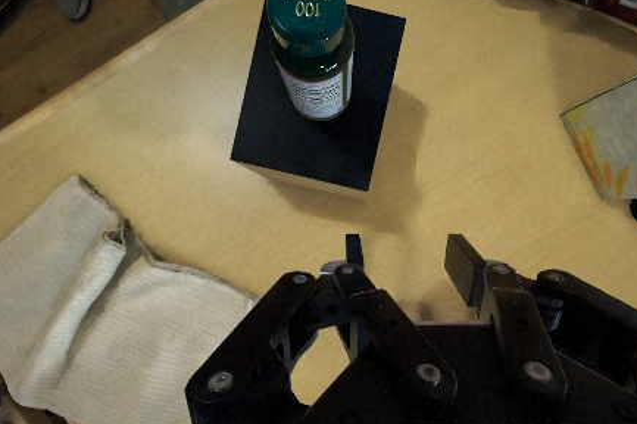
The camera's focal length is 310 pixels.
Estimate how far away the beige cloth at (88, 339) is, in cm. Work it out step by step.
True span ≈ 21.7 cm
Opposite edges: (40, 409), (149, 252)
Span in the image = √((149 − 40)² + (409 − 252)²) = 191 px
Depth = focal length × true span ÷ span in the image = 310 × 21.7 ÷ 191 = 35.2 cm
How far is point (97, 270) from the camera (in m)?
0.32
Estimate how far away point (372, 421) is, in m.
0.07
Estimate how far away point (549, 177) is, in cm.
38.0
